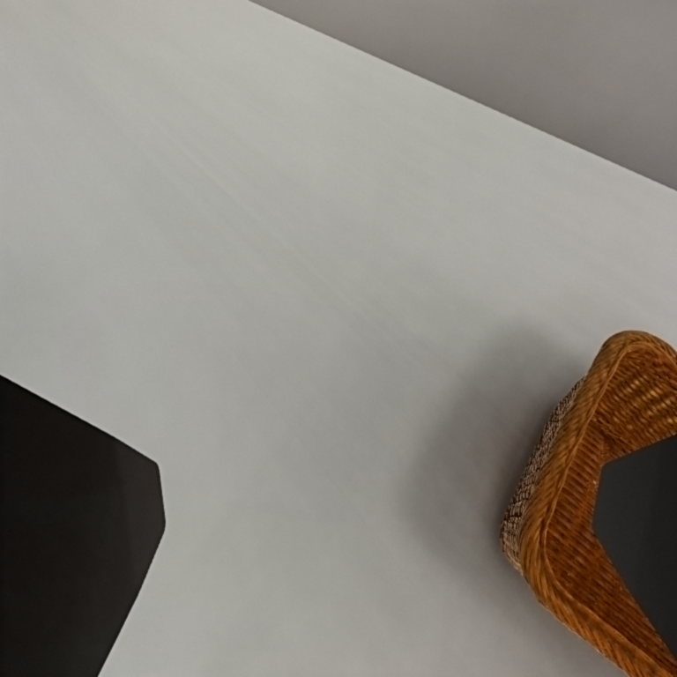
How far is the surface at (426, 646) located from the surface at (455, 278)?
~26 cm

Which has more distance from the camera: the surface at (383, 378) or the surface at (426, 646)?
the surface at (383, 378)

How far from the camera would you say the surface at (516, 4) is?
~51 cm

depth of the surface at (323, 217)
~46 cm

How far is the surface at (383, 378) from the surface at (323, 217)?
~13 cm

